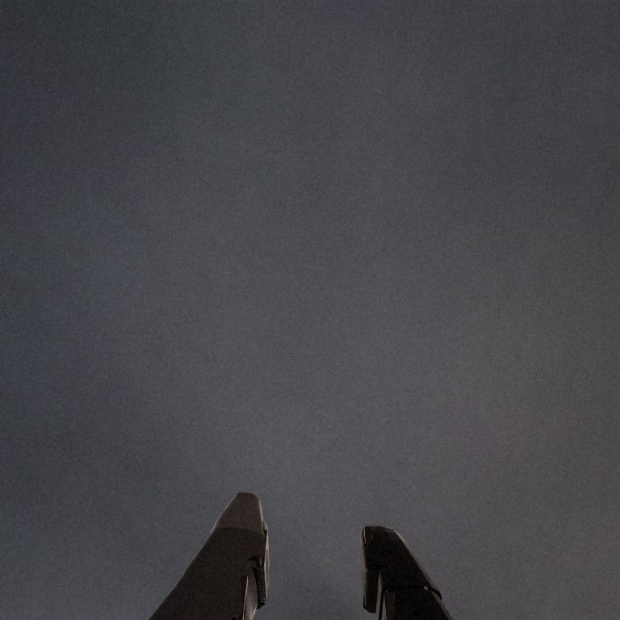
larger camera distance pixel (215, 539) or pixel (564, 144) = pixel (564, 144)
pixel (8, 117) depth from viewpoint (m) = 0.18
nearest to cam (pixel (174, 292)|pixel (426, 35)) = pixel (426, 35)
